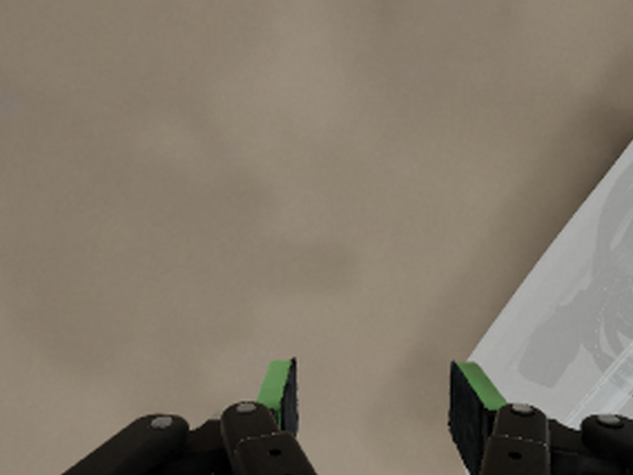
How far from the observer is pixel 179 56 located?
0.853ft

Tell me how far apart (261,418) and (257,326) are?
21.7 centimetres

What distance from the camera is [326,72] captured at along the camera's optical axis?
0.26m

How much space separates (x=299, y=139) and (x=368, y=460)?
249 mm

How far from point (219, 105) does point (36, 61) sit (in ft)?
0.31

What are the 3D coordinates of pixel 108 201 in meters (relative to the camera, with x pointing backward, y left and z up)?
(-0.303, 0.118, 0.023)

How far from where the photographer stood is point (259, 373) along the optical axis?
36.1cm

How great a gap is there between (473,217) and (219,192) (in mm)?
148

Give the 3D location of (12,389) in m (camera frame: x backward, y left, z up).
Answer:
(-0.377, 0.203, -0.098)

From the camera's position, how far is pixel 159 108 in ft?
0.90

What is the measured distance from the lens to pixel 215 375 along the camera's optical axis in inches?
14.32

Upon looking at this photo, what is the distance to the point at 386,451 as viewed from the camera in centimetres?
39.2

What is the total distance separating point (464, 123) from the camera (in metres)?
0.27

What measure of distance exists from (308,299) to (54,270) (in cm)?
15.5

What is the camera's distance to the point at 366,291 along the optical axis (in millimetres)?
325

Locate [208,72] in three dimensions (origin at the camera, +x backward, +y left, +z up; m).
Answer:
(-0.263, 0.055, 0.088)

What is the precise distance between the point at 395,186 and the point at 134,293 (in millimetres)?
174

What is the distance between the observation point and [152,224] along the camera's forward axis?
30.9 cm
